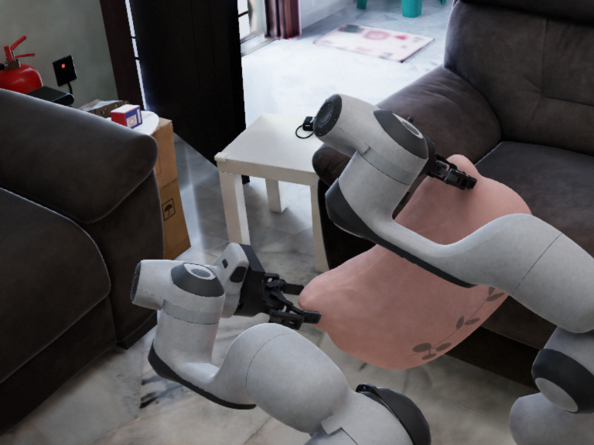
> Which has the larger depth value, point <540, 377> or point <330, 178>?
Point <330, 178>.
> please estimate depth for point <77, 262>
Around 177 centimeters.
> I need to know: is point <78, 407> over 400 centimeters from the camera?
Nope.
